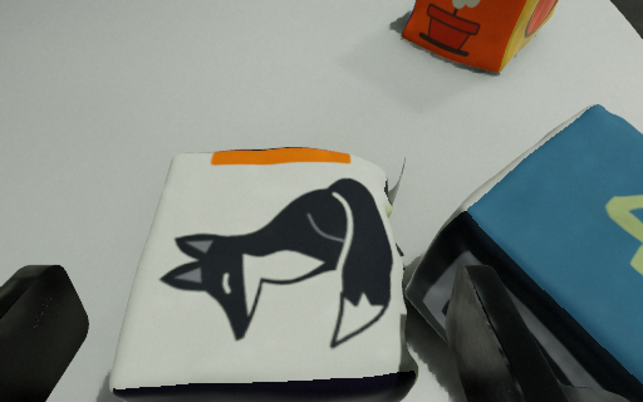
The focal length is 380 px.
Does the spot at pixel (335, 233) lie closer than 0.4 inches to the tips of the claw? (Y/N)

N

Which is closest to the pincers, the spot at pixel (600, 64) or the spot at pixel (68, 231)?

the spot at pixel (68, 231)

